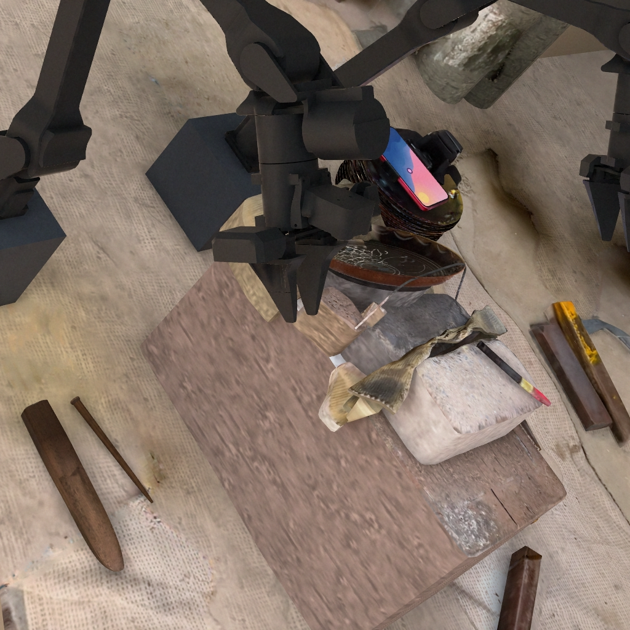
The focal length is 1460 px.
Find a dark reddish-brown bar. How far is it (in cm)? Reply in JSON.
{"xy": [525, 576], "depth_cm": 203.7}
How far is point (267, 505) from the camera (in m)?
1.779
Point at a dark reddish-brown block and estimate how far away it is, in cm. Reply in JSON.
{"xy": [544, 334], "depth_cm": 249.1}
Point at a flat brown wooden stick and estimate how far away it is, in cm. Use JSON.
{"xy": [78, 483], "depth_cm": 167.5}
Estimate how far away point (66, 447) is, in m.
1.686
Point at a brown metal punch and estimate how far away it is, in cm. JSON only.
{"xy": [107, 445], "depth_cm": 175.1}
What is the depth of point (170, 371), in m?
1.850
